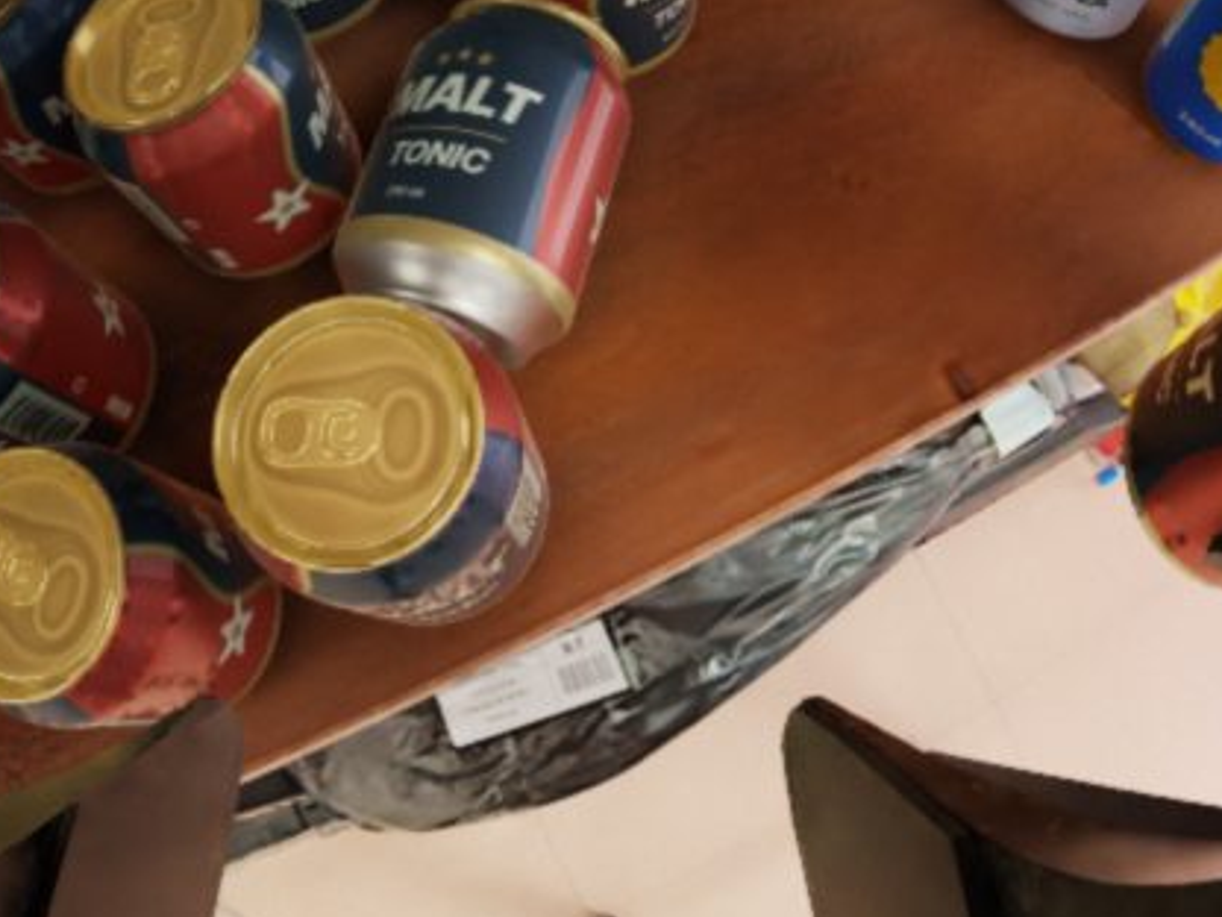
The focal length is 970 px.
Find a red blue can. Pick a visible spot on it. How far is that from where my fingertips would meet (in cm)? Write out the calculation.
Where the fingertips would meet: at (505, 699), depth ≈ 13.8 cm
Red blue can: at (512, 221), depth ≈ 22.1 cm
Ahead = object depth − fingertip depth = 22.1 − 13.8 = 8.3 cm
Right of the fingertips ≈ 0.0 cm
Down from the fingertips ≈ -9.0 cm
Distance = √(ahead² + right² + down²) = √(8.3² + 0.0² + (-9.0)²) = 12.2 cm
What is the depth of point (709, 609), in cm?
67.6
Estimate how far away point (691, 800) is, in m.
1.187
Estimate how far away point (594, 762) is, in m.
0.675
